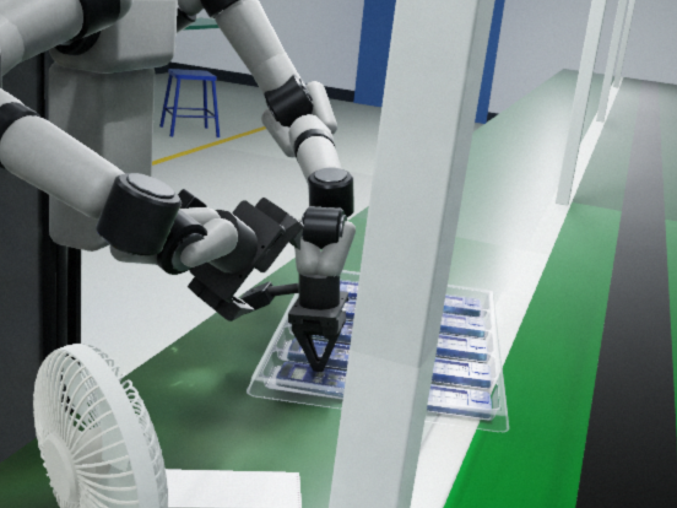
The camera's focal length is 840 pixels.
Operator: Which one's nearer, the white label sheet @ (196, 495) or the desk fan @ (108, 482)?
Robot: the desk fan
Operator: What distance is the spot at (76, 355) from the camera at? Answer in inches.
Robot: 23.0 inches
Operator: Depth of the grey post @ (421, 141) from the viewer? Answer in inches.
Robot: 20.9 inches
